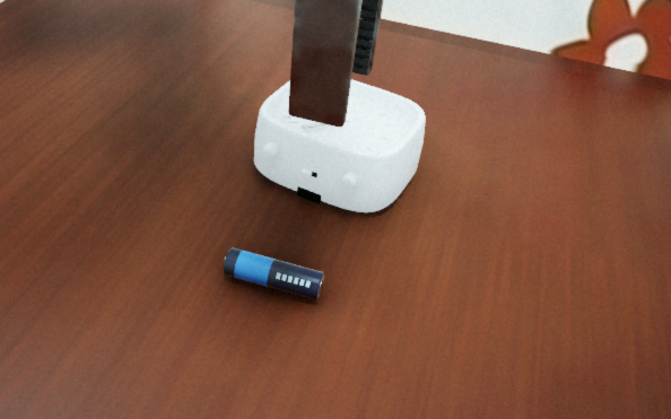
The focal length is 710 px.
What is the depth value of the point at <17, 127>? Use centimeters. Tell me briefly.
Roughly 44 centimetres from the viewpoint.

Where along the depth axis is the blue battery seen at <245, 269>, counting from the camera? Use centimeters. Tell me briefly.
About 35 centimetres.

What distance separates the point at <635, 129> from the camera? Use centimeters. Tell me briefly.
Around 53 centimetres.

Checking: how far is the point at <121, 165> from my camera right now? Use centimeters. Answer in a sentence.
It's 42 centimetres away.

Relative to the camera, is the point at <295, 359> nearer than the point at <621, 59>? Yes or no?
yes

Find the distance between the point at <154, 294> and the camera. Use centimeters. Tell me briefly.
Approximately 34 centimetres.

